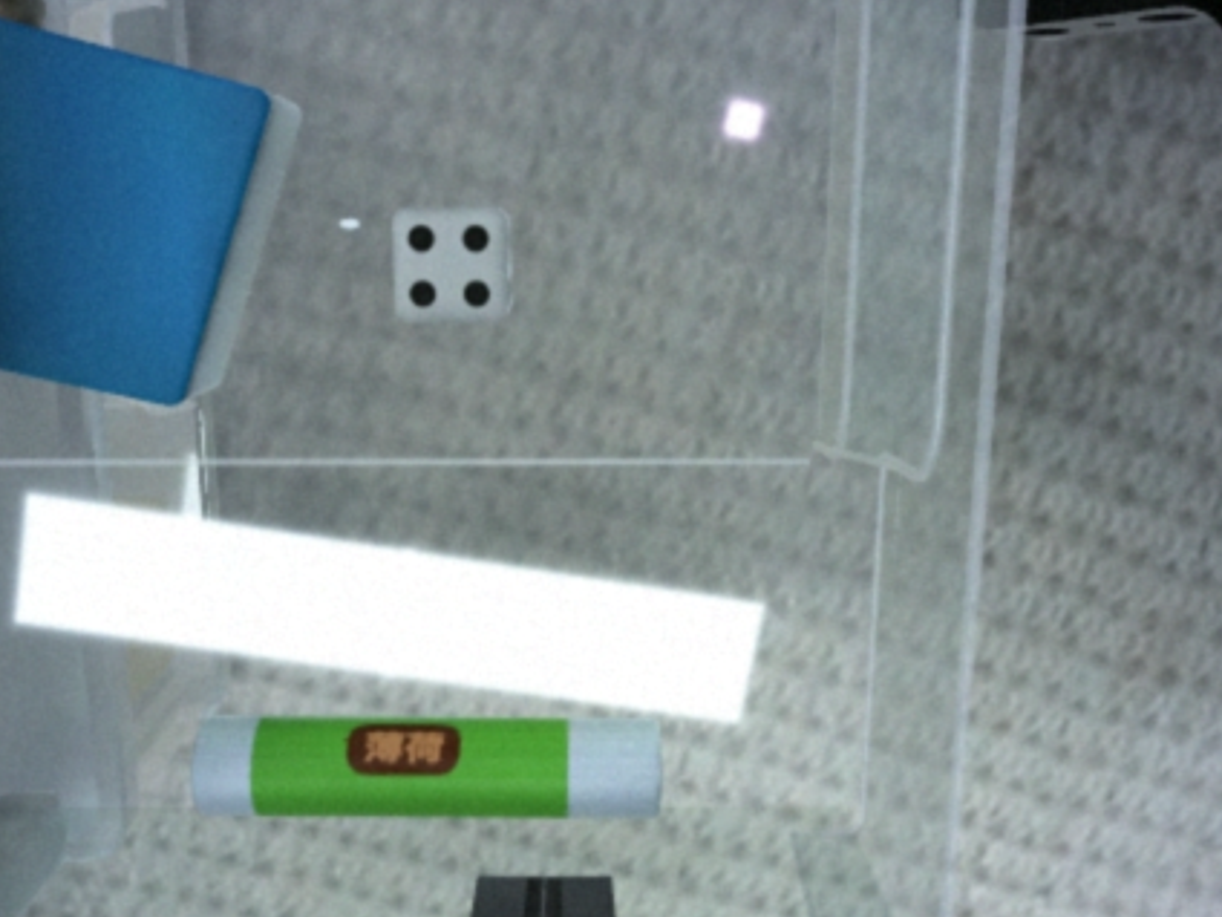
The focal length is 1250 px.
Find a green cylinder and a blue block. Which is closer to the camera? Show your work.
Green cylinder: at (433, 759), depth ≈ 19.1 cm
Blue block: at (168, 185), depth ≈ 16.3 cm
Comparison: 16.3 < 19.1
Answer: blue block
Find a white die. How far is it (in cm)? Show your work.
Position in the image: (462, 243)
Endpoints: (392, 265), (513, 265)
Apparent size = 513 - 392 = 121 px
True size ≈ 1.6 cm
Distance = focal length · true size / apparent size = 1250 · 1.6 / 121 = 16.5 cm
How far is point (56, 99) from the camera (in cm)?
16.1
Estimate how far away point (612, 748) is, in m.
0.192
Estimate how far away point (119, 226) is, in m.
0.165
